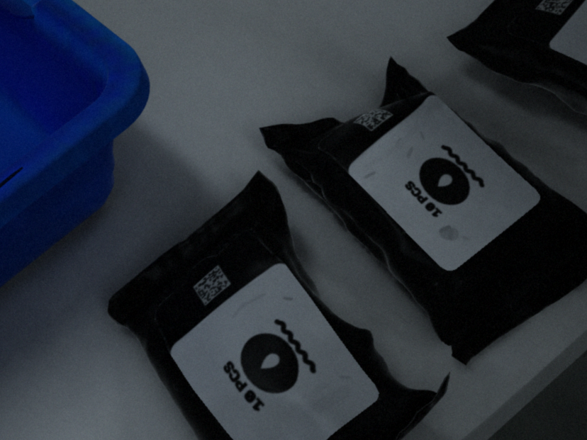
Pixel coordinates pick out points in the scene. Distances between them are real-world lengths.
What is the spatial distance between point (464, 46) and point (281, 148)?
111 mm

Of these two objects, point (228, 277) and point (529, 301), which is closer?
point (228, 277)

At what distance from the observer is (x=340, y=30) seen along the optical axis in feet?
1.41

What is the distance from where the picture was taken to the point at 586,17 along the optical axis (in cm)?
38.0

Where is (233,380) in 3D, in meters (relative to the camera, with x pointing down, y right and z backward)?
(0.056, -0.021, -0.273)

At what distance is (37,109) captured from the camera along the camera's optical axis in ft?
1.25

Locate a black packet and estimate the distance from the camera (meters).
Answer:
[554,37], 0.377 meters

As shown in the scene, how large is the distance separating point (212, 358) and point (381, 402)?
6.1 centimetres

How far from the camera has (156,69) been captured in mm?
416

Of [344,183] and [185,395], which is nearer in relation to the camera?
[185,395]

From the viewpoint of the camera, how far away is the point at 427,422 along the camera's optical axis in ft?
0.99

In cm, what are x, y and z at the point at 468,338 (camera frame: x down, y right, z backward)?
(4.8, 7.0, -32.2)

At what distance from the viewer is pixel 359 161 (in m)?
0.34

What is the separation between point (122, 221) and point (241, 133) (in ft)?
0.24

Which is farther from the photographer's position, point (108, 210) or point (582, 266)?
point (108, 210)

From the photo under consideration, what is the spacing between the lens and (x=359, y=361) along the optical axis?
0.28 metres

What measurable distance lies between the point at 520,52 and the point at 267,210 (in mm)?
152

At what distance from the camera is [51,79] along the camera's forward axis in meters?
0.35
